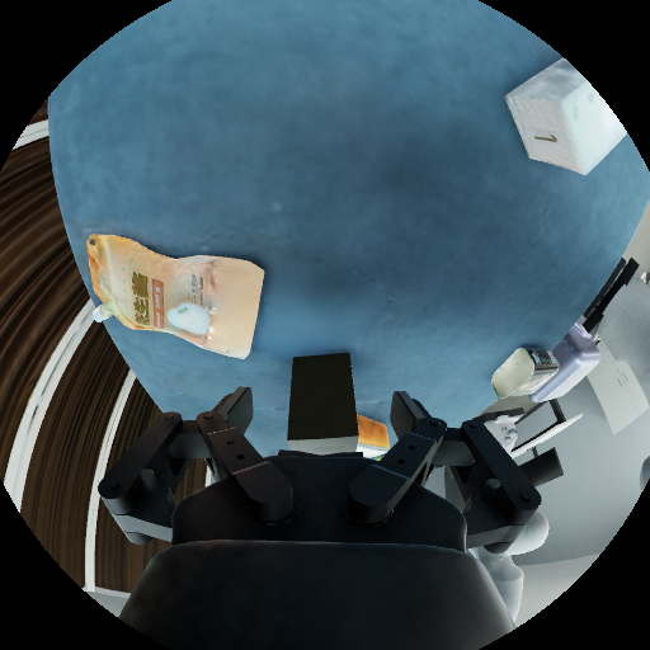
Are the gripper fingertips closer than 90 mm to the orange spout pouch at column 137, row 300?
no
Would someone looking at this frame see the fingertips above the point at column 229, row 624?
yes
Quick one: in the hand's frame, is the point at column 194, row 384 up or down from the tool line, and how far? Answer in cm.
6.1 cm down
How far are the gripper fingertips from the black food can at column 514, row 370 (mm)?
~343 mm
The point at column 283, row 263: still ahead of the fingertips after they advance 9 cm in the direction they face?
no
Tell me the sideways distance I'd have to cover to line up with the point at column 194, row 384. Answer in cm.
18.5 cm left
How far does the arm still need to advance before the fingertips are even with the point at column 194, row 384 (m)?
~0.159 m
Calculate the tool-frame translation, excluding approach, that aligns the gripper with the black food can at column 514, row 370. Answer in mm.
303 mm right / 47 mm down
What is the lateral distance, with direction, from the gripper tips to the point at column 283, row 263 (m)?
0.031 m left
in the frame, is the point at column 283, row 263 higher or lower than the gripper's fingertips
higher
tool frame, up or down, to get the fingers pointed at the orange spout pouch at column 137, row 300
up
